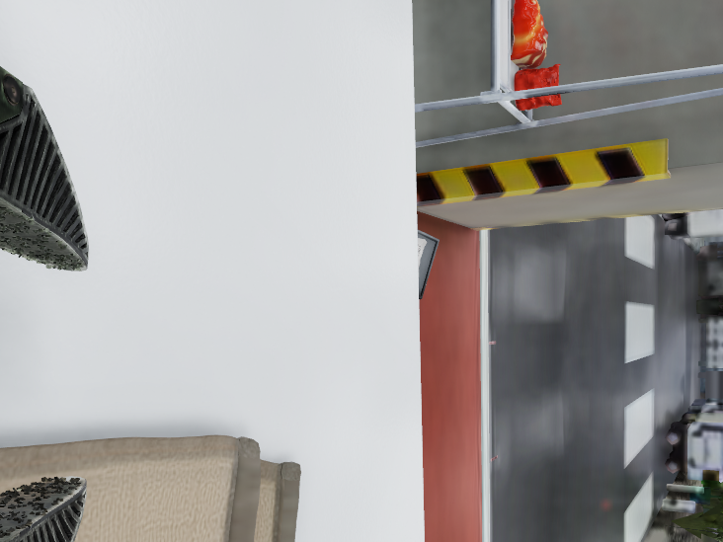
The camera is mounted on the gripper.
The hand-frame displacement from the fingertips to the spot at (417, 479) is 0.10m to the right, 0.07m down and 0.31m forward.
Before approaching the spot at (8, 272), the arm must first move 0.04m to the left and 0.03m up.
